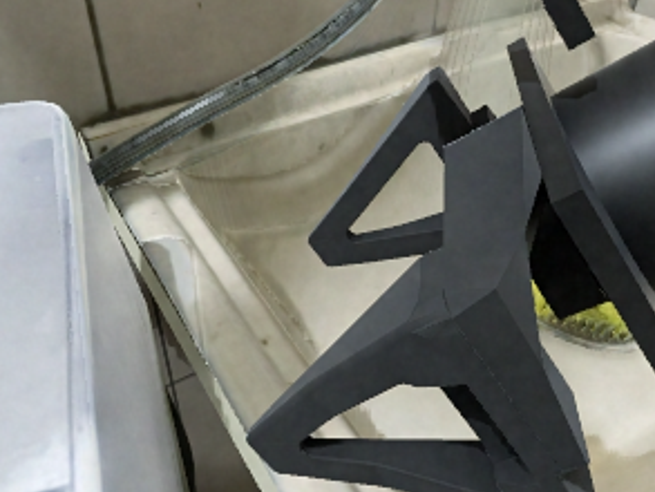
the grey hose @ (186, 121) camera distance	41.3cm
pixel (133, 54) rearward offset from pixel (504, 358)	33.6cm
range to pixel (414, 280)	12.2cm
